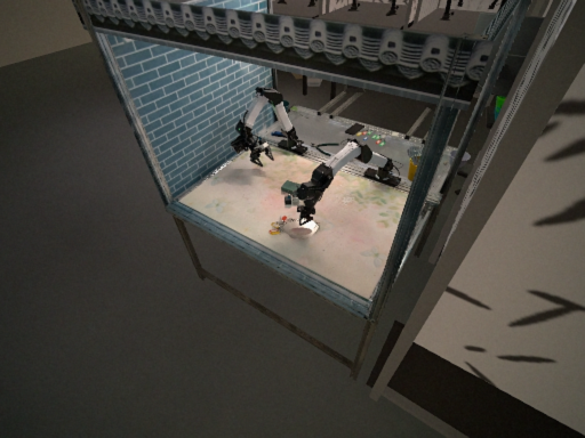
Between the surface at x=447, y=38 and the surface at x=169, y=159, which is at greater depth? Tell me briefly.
The surface at x=169, y=159.
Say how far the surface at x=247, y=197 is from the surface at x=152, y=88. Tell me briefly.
It's about 0.67 m.
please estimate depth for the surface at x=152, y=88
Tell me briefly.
About 1.34 m.
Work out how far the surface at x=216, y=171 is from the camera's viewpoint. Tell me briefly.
1.82 m from the camera.
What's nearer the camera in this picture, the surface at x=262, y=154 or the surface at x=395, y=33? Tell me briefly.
The surface at x=395, y=33 is in front.
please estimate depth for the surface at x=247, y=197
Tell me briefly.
Roughly 1.63 m from the viewpoint.
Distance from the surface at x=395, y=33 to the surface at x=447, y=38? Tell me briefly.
0.09 m or so.
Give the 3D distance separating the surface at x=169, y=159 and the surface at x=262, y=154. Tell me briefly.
approx 0.58 m
